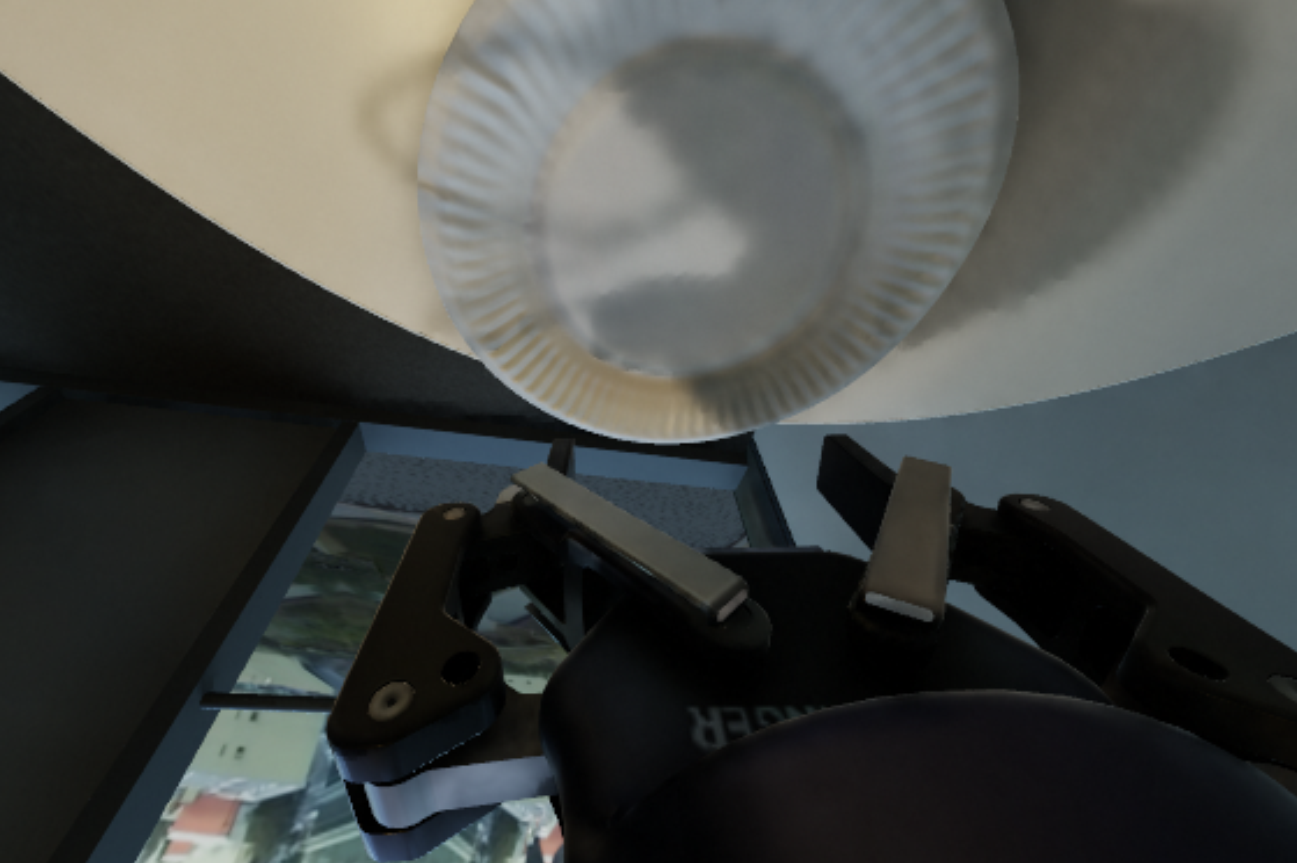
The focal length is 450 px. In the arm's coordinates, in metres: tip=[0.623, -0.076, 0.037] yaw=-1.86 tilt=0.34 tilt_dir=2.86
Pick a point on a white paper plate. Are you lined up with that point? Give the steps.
White paper plate: pixel (725, 98)
Spot straight below the gripper: (663, 332)
Offset right in the picture ≈ 0.017 m
Offset up in the picture ≈ 0.100 m
Picture right, in the arm's axes = (cos(yaw), sin(yaw)) = (cos(-1.86), sin(-1.86)) = (-0.285, -0.958)
Picture up, in the arm's axes = (-sin(yaw), cos(yaw)) = (0.958, -0.285)
Move = offset right * picture right + offset up * picture up = 0.017 * (-0.285, -0.958) + 0.100 * (0.958, -0.285) = (0.091, -0.045) m
Goal = tip + move = (0.623, -0.076) + (0.091, -0.045) = (0.714, -0.121) m
Distance to move = sqrt(0.091^2 + (-0.045)^2) = 0.102 m
Lined up (within 0.02 m)? 0.102 >= 0.02, so no
